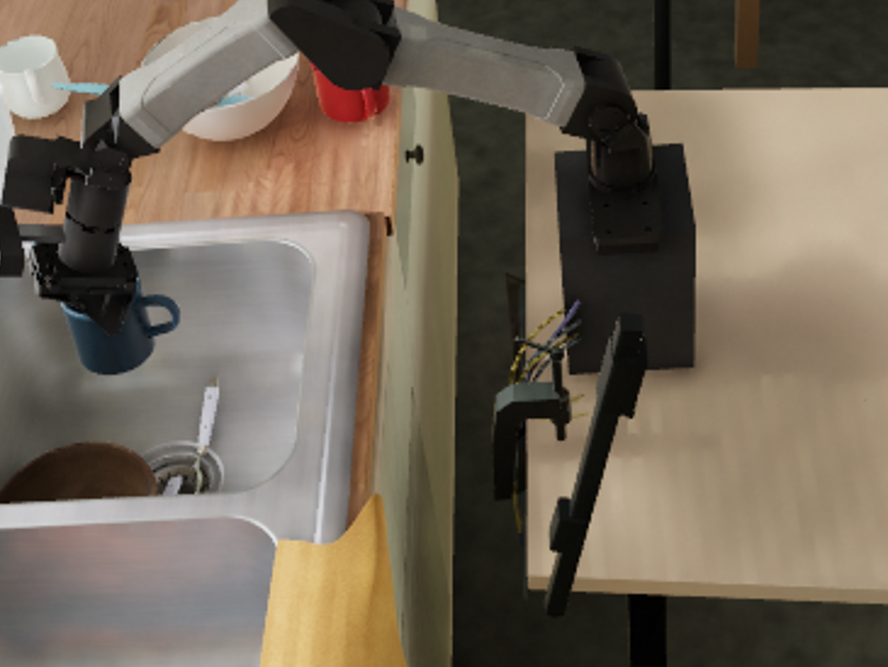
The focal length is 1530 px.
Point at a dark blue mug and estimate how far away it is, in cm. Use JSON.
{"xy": [91, 351], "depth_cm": 166.0}
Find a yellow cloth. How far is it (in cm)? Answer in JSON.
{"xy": [324, 609], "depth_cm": 134.0}
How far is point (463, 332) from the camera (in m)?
2.88
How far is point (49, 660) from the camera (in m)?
1.56
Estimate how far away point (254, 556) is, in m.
1.47
